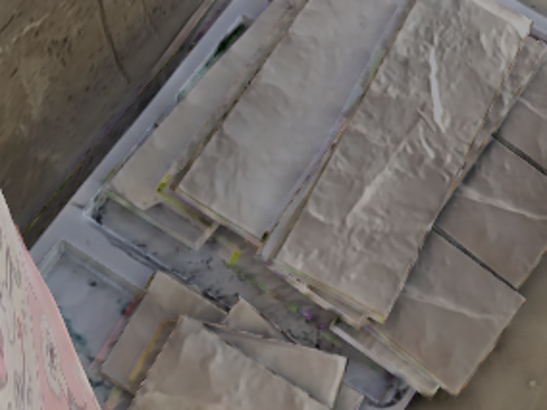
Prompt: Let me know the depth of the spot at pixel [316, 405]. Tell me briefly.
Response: About 1158 mm from the camera.

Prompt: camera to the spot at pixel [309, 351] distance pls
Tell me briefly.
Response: 1177 mm from the camera.

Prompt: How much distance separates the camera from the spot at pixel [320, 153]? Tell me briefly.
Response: 1233 mm from the camera.

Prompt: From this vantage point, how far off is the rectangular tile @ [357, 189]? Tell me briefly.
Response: Roughly 1198 mm from the viewpoint.

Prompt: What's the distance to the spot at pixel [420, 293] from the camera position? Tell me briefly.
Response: Depth: 1200 mm.

